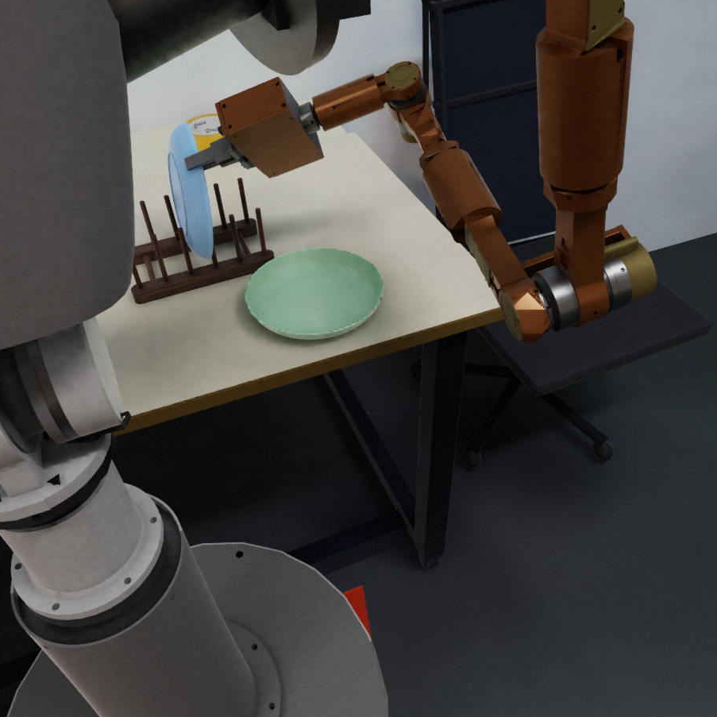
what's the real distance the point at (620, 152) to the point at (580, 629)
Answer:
111.1 centimetres
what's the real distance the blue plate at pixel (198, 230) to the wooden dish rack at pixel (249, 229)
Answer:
17.9 centimetres
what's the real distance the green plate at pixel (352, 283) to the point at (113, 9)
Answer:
65.7 centimetres
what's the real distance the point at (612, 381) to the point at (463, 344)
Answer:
101.8 centimetres
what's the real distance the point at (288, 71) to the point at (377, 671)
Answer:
84.4 centimetres
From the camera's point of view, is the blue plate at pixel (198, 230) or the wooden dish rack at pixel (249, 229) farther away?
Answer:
The wooden dish rack
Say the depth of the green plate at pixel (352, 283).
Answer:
93.8 centimetres
